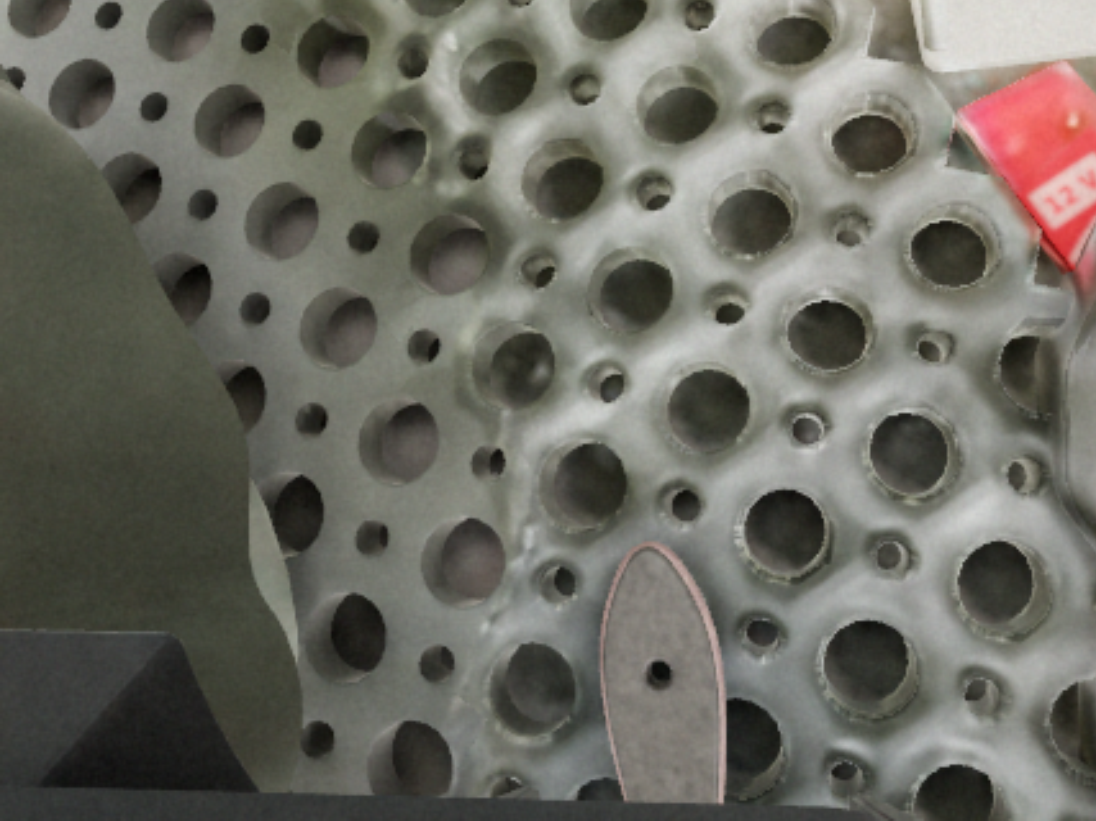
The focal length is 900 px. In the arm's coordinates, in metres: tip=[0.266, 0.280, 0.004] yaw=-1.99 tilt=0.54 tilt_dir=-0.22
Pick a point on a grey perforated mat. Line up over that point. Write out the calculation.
Grey perforated mat: at (299, 132)
Going straight down, the gripper lands at: (729, 698)
Offset right in the image ~ -0.130 m
Offset up in the image ~ 0.156 m
Image right, in the arm's axes = (cos(yaw), sin(yaw)) = (cos(-1.99), sin(-1.99)) = (-0.407, -0.913)
Image up, in the arm's axes = (-sin(yaw), cos(yaw)) = (0.913, -0.407)
Move = offset right * image right + offset up * image up = -0.130 * (-0.407, -0.913) + 0.156 * (0.913, -0.407) = (0.195, 0.055) m
New position = tip + move = (0.266, 0.280) + (0.195, 0.055) = (0.461, 0.335) m
Distance to move = sqrt(0.195**2 + 0.055**2) = 0.203 m
Lined up already (within 0.02 m)? 0.203 >= 0.02, so no
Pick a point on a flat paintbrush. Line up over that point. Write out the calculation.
Flat paintbrush: at (668, 717)
Going straight down, the gripper lands at: (729, 698)
Offset right in the image ~ -0.014 m
Offset up in the image ~ -0.002 m
Image right, in the arm's axes = (cos(yaw), sin(yaw)) = (cos(-1.99), sin(-1.99)) = (-0.407, -0.913)
Image up, in the arm's axes = (-sin(yaw), cos(yaw)) = (0.913, -0.407)
Move = offset right * image right + offset up * image up = -0.014 * (-0.407, -0.913) + (-0.002) * (0.913, -0.407) = (0.004, 0.014) m
New position = tip + move = (0.266, 0.280) + (0.004, 0.014) = (0.270, 0.294) m
Distance to move = sqrt(0.004**2 + 0.014**2) = 0.015 m
Lined up already (within 0.02 m)? 0.015 < 0.02, so yes
